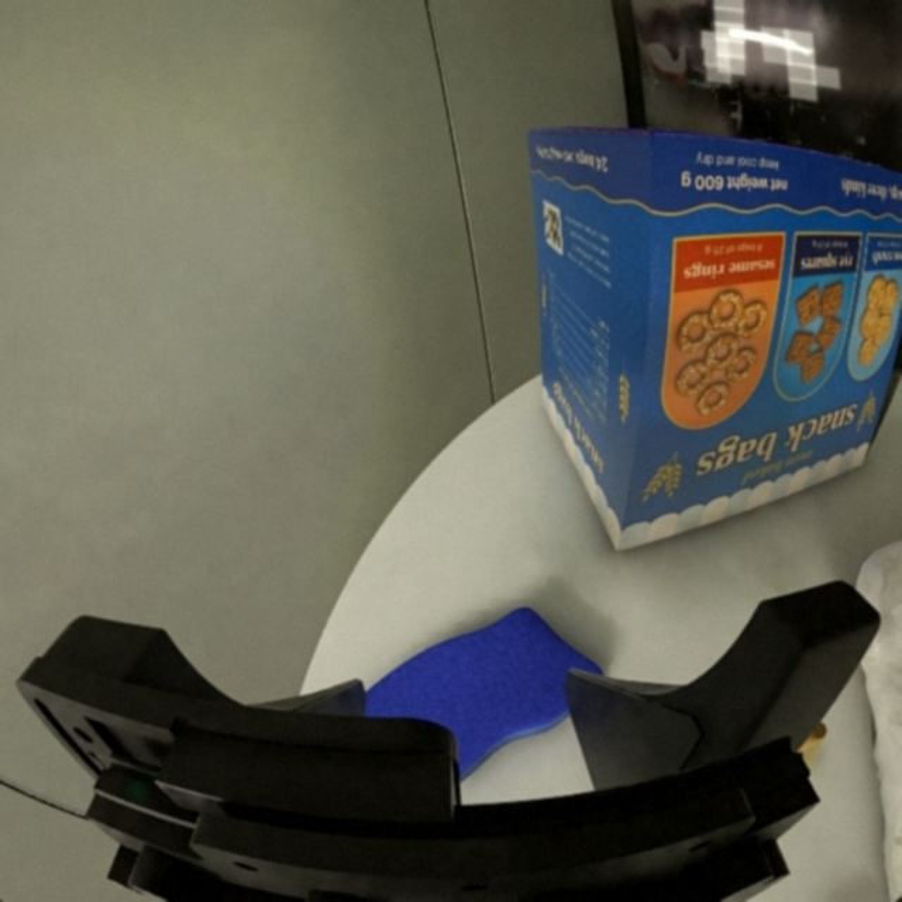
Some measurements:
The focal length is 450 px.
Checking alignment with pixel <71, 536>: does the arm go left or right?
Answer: left
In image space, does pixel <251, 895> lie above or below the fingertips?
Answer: below
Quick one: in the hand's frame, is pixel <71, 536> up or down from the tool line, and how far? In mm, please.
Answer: down by 50 mm
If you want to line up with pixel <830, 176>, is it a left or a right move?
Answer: right
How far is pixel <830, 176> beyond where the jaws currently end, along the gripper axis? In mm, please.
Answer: approx. 56 mm
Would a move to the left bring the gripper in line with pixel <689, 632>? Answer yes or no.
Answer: no
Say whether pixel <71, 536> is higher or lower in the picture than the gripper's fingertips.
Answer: higher
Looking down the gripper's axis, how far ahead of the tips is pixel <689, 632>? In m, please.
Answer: approx. 0.051 m
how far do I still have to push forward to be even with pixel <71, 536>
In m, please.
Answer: approx. 0.152 m
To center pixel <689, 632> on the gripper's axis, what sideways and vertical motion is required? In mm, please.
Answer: right by 126 mm; down by 36 mm
